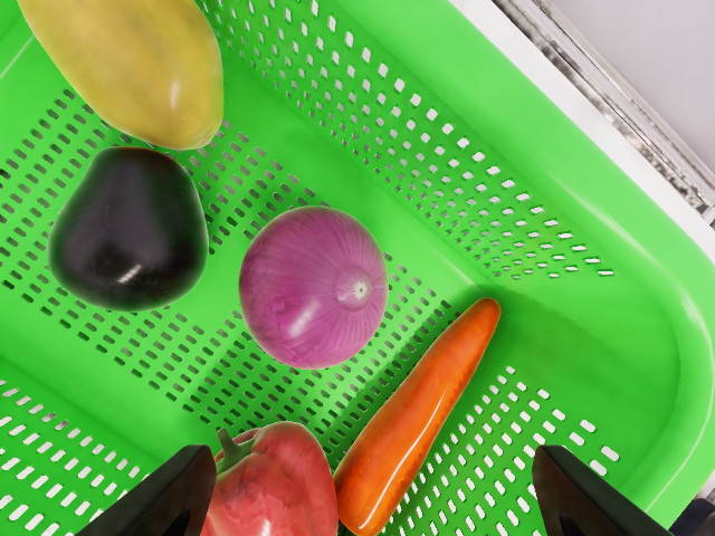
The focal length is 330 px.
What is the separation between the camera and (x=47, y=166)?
0.567 ft

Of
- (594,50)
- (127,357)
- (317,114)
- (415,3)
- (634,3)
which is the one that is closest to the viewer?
(415,3)

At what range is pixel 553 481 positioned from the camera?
0.080 m

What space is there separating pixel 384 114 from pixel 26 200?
193 millimetres

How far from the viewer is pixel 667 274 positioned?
0.342 feet

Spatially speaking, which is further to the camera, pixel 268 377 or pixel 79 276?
pixel 268 377

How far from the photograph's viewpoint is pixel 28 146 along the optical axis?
17.6 cm

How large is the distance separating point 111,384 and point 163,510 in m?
0.149

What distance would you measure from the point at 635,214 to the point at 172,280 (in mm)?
172

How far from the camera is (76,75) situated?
0.127 metres

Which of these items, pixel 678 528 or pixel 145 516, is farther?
pixel 678 528

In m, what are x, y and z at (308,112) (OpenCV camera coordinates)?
(-0.024, -0.078, 0.164)

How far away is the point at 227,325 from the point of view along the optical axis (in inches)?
7.40

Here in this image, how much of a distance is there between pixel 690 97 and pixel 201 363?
0.372m

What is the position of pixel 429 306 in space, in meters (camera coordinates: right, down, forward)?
(0.043, 0.023, 0.197)

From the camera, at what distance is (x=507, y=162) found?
106mm

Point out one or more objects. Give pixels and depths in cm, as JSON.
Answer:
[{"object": "purple onion", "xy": [292, 267], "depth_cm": 12.7}, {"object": "dark avocado", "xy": [107, 245], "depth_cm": 12.5}, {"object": "green plastic basket", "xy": [604, 331], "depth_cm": 14.0}, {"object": "orange carrot", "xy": [461, 350], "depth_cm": 17.5}]

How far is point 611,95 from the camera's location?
0.221 m
